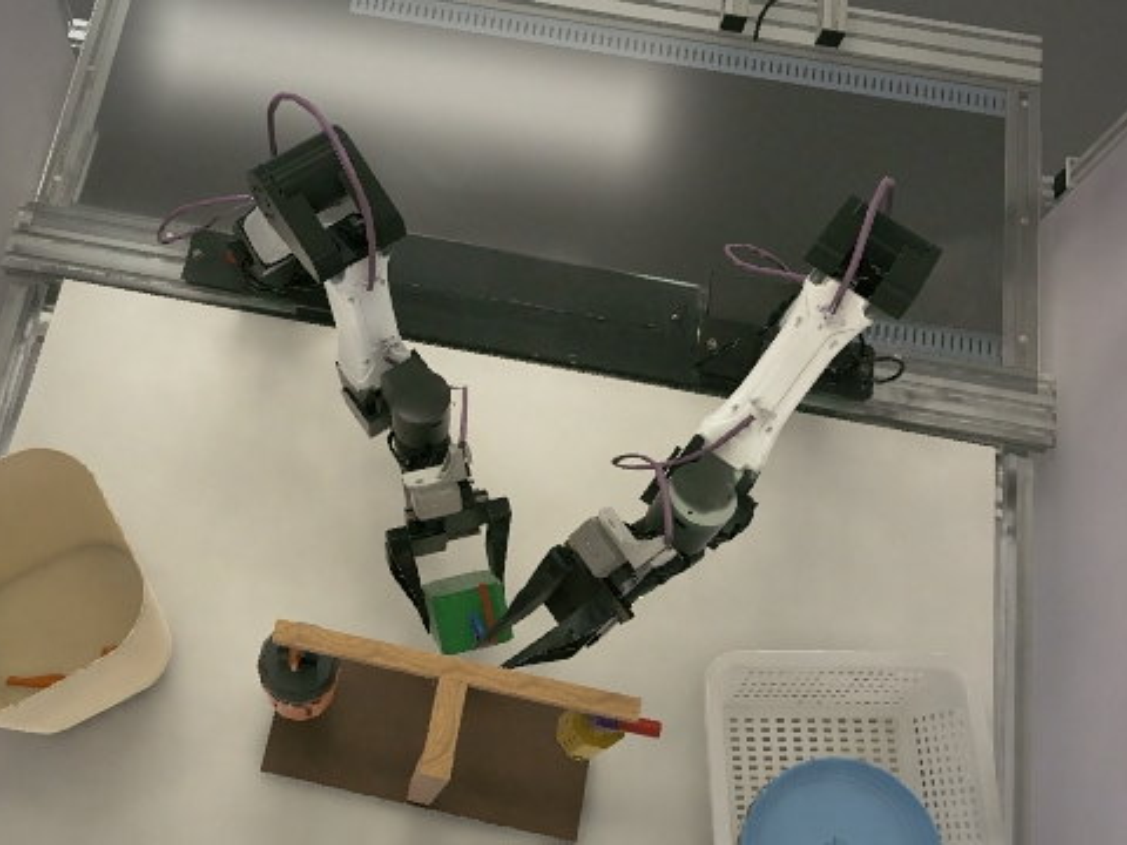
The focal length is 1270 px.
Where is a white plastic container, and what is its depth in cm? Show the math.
Pixel: (937, 686)
Edge pixels: (706, 747), (990, 747)
Size in pixels = 990 - 706 = 284 px
True size ≈ 27.6 cm
Depth = focal length * true size / size in pixels = 1270 * 27.6 / 284 = 123.4 cm
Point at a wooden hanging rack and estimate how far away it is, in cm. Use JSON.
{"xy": [475, 761], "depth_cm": 131.4}
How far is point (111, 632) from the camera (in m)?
1.360
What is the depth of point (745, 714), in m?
1.340
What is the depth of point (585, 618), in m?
1.021
